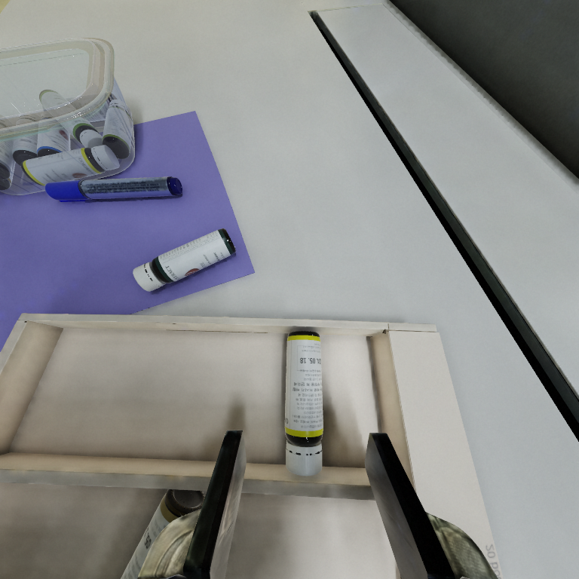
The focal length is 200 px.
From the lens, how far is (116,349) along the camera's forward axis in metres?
0.154

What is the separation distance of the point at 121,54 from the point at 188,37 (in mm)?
117

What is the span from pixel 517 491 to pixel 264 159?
344mm

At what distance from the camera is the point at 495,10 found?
0.859 feet

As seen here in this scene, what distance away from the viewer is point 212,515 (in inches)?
2.37

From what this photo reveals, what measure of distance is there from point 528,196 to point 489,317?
6.18 inches

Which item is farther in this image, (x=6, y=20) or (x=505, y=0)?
(x=6, y=20)

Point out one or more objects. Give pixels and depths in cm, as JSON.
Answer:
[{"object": "marker", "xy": [157, 184], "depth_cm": 19.8}, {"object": "white bottle", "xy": [300, 386], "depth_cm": 12.3}]

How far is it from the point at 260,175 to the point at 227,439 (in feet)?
0.787

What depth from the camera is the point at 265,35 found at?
1.175 ft

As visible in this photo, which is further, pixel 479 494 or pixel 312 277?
pixel 312 277

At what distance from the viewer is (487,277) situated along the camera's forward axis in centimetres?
18.8

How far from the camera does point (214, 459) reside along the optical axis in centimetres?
12.9

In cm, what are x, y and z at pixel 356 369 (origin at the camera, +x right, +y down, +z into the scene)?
(4.9, 5.9, 14.9)

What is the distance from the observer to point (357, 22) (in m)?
0.375

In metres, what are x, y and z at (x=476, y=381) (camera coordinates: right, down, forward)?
(0.137, 0.067, 0.147)

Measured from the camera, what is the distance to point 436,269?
0.597ft

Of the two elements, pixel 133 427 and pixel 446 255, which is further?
pixel 446 255
